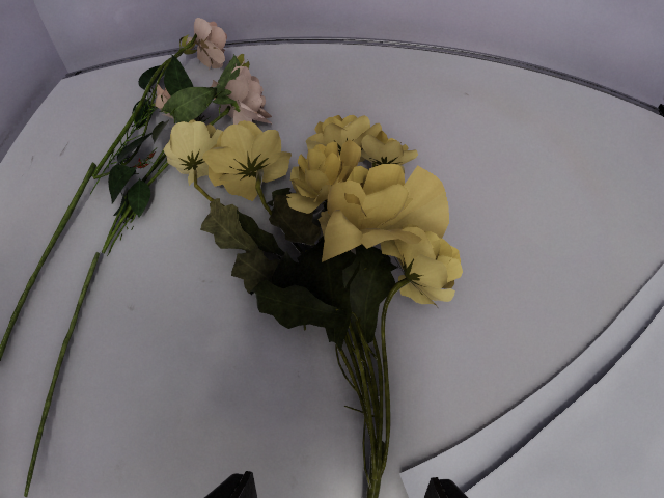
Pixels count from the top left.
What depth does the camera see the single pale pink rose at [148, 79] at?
33.6 cm
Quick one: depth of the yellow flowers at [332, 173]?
21.4 cm
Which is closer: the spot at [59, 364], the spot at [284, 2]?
the spot at [59, 364]
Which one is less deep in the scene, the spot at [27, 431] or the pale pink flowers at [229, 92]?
the spot at [27, 431]
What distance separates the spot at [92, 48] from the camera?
39.6 cm
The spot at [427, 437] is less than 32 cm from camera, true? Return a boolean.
true
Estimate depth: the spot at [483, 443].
17.9 cm
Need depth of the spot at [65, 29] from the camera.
35.2 cm
